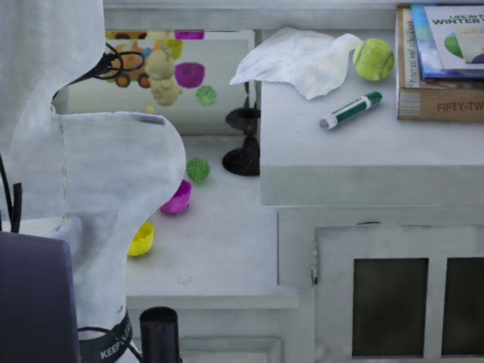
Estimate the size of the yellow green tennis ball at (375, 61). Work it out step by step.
Actual size ≈ 6.2 cm
Endpoints: (359, 44), (388, 74)
Apparent size = √((388 − 359)² + (74 − 44)²) = 42 px
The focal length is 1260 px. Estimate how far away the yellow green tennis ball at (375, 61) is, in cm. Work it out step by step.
Distance = focal length × actual size / apparent size = 1260 × 6.2 / 42 = 186.0 cm
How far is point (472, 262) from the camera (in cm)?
179.2
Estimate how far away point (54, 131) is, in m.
1.308
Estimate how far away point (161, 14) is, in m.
2.037
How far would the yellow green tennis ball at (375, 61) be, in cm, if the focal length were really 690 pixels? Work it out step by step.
Distance = focal length × actual size / apparent size = 690 × 6.2 / 42 = 101.9 cm
